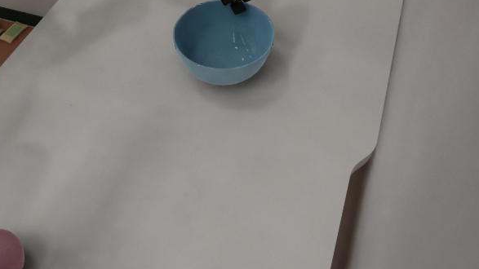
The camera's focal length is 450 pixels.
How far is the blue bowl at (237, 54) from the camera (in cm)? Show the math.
Actual size ≈ 14.8 cm
Opposite edges: (174, 41), (273, 41)
Size in pixels = 273 − 174 = 99 px
Depth = focal length × actual size / size in pixels = 450 × 14.8 / 99 = 67.3 cm
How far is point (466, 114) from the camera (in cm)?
28.4
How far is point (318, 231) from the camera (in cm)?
54.5
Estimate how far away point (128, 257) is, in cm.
54.3
